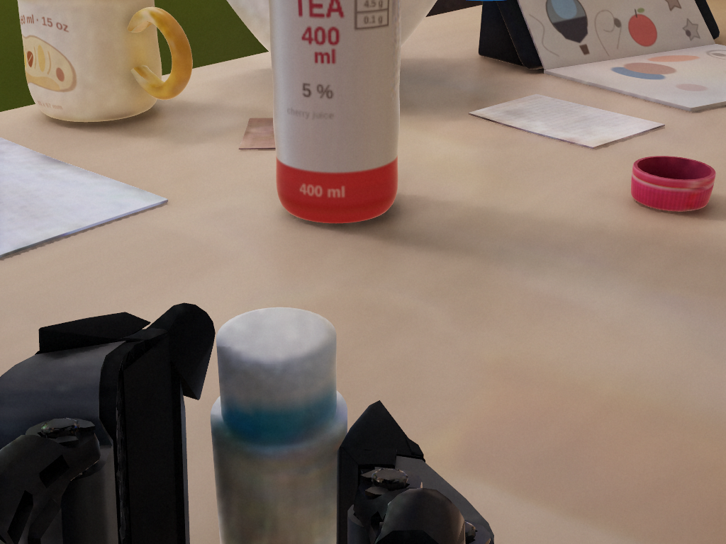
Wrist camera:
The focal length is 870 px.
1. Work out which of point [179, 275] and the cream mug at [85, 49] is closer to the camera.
Should be point [179, 275].
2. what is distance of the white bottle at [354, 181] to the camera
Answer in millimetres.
The depth is 419 millimetres.
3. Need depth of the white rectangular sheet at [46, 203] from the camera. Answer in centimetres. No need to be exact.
45 centimetres.
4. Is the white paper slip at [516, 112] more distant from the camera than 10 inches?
Yes.
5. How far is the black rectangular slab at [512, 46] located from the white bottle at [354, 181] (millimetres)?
roughly 399 millimetres
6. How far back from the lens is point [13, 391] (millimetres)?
Its depth is about 127 millimetres.
